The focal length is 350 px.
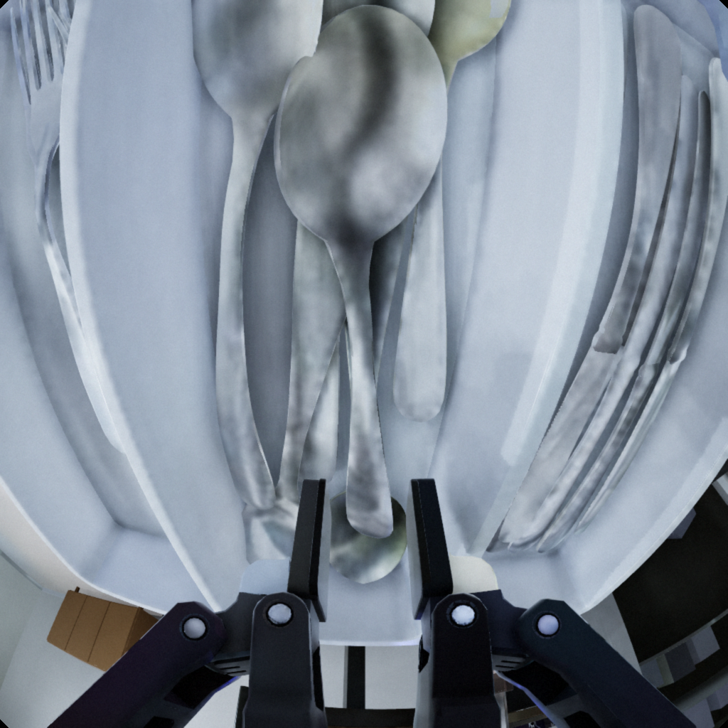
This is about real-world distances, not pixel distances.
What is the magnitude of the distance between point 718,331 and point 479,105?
0.363 feet

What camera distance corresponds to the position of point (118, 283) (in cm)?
5.8

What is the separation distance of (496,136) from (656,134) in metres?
0.051

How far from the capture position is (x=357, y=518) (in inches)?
5.06

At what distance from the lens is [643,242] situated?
7.4cm

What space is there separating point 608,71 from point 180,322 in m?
0.107

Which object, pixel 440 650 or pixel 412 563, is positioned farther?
pixel 412 563

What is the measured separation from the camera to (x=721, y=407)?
0.252ft

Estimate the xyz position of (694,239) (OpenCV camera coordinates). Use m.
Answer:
(0.112, -0.042, 0.076)

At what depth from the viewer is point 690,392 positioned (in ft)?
0.301

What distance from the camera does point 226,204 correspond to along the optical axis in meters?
0.073

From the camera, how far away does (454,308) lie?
0.316 feet

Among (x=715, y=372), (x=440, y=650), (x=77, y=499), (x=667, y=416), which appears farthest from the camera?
(x=77, y=499)

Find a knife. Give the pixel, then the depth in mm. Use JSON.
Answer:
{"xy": [562, 428], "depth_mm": 108}

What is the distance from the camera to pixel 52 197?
7.5 cm

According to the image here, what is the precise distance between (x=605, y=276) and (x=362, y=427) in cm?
9.0

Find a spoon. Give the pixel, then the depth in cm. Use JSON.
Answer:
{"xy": [333, 161], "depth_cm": 5.8}

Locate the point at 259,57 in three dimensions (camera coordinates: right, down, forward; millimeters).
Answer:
(-26, -75, 60)

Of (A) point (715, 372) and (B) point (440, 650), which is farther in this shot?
(A) point (715, 372)
